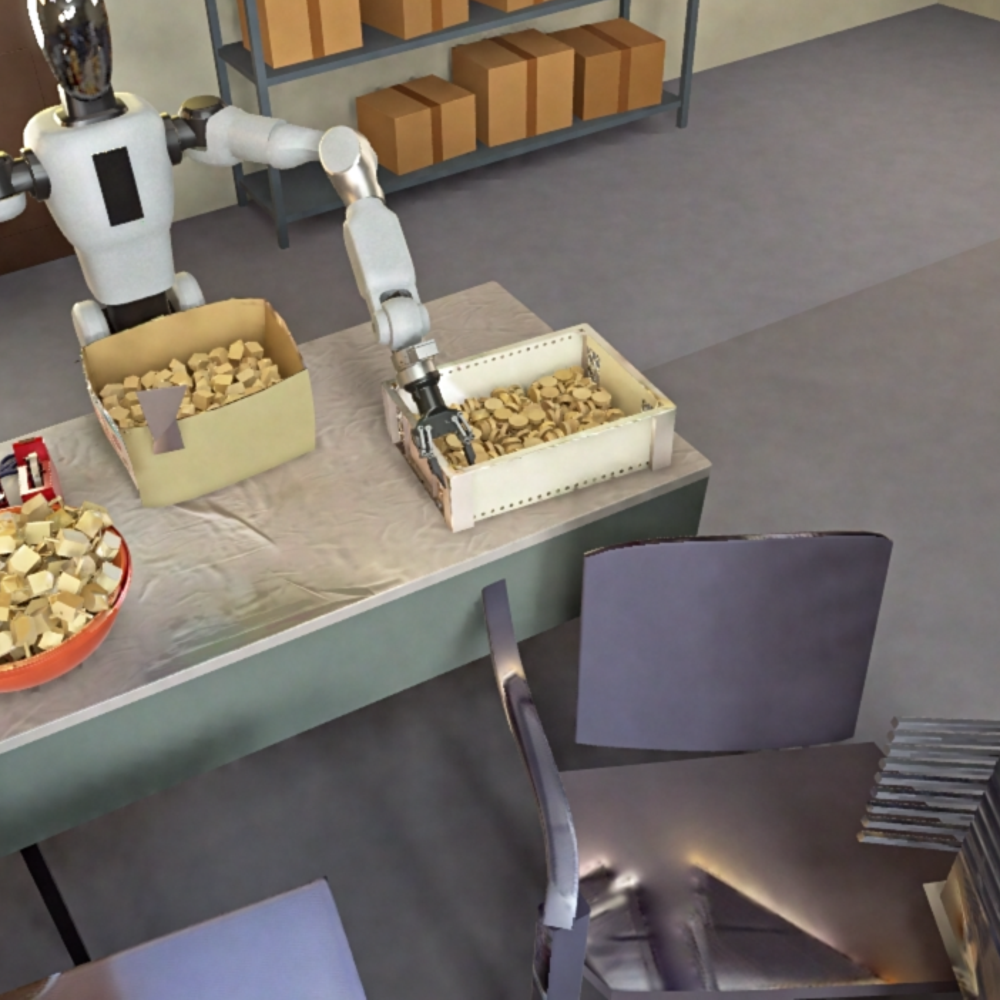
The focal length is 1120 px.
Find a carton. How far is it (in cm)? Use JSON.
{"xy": [268, 426], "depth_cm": 214.5}
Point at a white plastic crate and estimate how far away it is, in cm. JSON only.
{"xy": [590, 455], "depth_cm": 204.1}
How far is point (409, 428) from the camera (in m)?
2.141
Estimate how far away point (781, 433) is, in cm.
335.0
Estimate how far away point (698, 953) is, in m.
1.702
